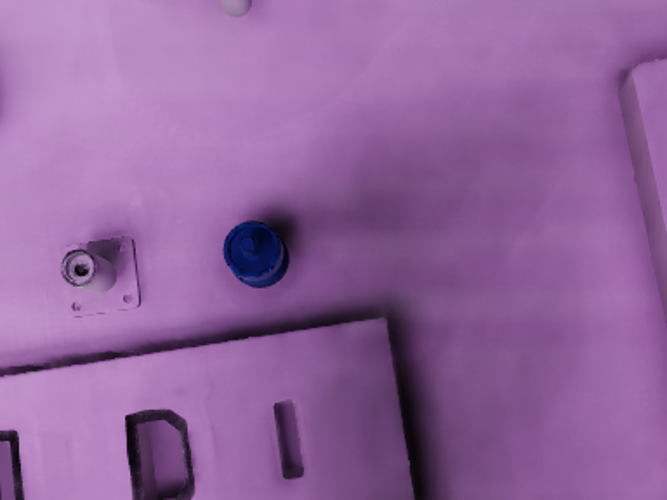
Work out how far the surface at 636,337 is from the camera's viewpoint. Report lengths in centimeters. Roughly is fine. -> I'd estimate 21cm.
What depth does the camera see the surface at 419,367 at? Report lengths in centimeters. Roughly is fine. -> About 21cm from the camera.
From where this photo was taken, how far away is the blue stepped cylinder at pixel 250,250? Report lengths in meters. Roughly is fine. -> Estimated at 0.20m.
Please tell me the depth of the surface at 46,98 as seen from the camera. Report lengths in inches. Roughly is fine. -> 9in from the camera.
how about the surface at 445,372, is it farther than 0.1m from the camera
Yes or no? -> yes
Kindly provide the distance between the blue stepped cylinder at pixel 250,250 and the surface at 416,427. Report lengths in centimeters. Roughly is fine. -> 6cm
